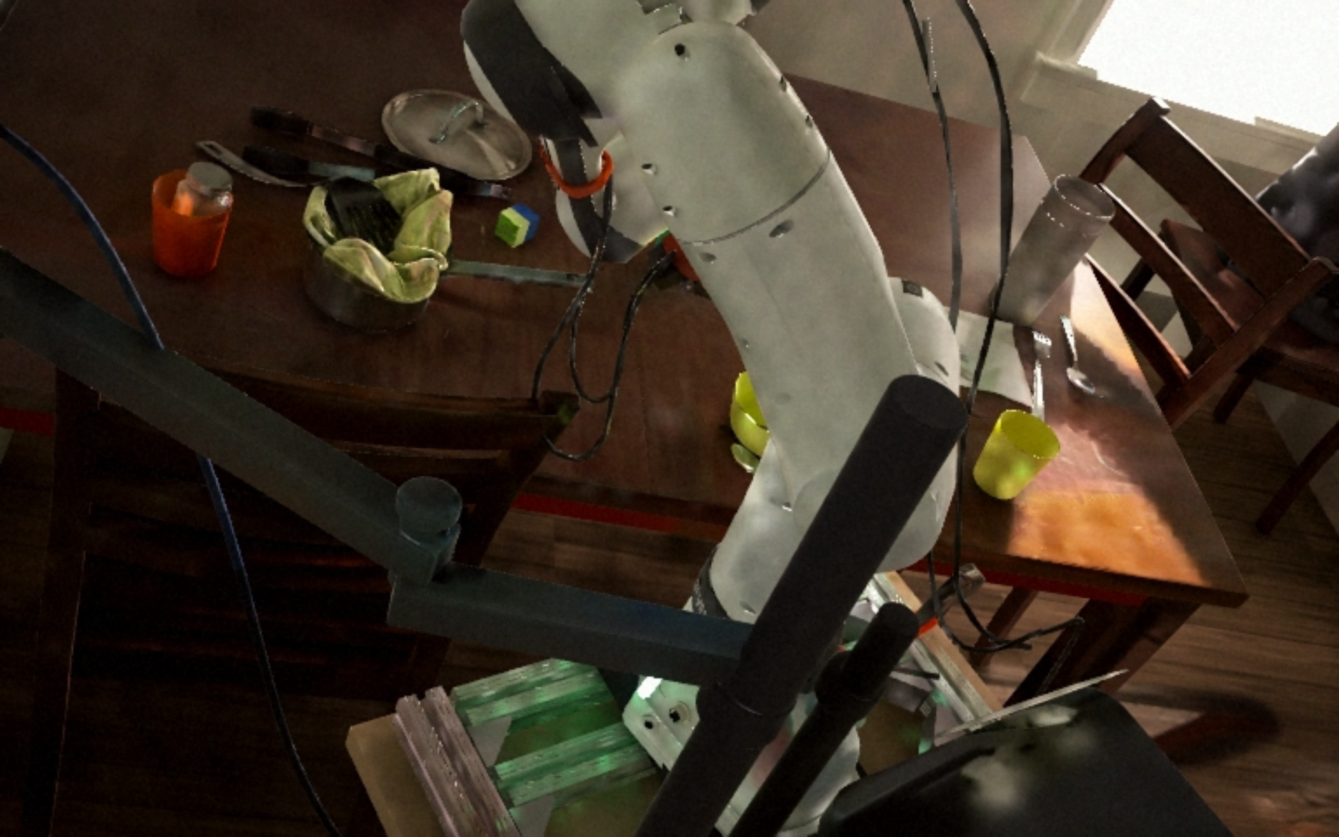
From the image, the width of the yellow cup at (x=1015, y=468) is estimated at 0.07 metres.
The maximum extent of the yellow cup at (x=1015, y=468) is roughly 0.10 metres.
